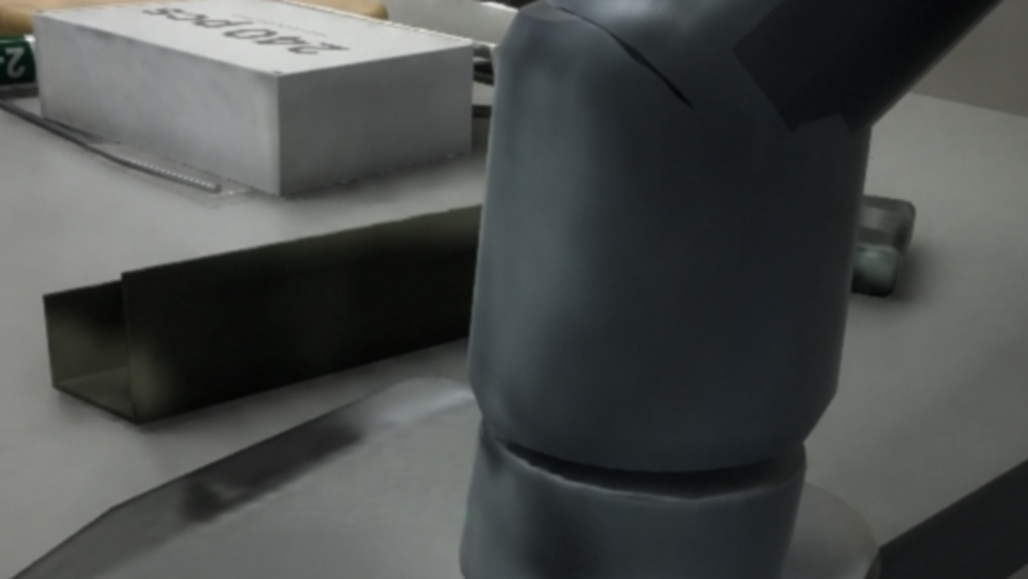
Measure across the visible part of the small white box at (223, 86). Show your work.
True size ≈ 13.7 cm
Edge pixels: (35, 50), (471, 134)
Size in the image = √((471 - 35)² + (134 - 50)²) = 444 px
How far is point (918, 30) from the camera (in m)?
0.131
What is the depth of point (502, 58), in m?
0.139
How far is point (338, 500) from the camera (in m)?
0.200
